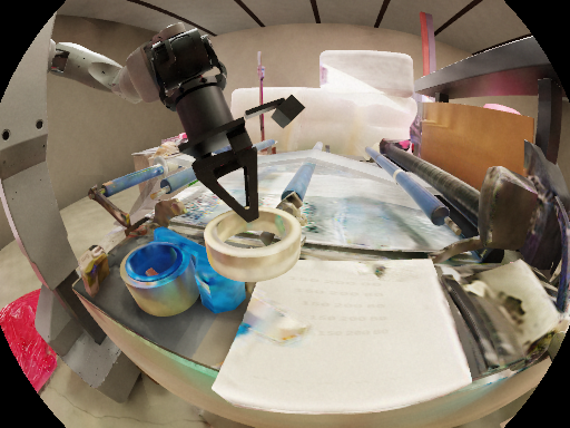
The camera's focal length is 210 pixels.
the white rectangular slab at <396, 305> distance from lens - 22.1 cm
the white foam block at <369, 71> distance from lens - 111.1 cm
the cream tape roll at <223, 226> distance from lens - 21.8 cm
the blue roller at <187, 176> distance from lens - 44.6 cm
